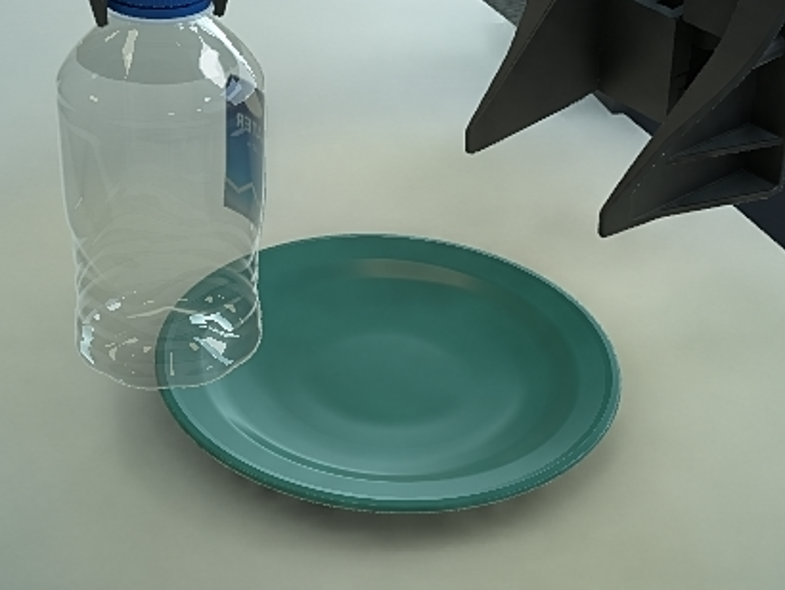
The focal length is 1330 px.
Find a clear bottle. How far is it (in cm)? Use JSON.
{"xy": [157, 294], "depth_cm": 39.5}
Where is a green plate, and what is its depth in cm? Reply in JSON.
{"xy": [351, 336], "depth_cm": 52.0}
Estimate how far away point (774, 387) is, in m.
0.520
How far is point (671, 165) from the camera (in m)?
0.501
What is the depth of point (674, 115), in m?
0.491
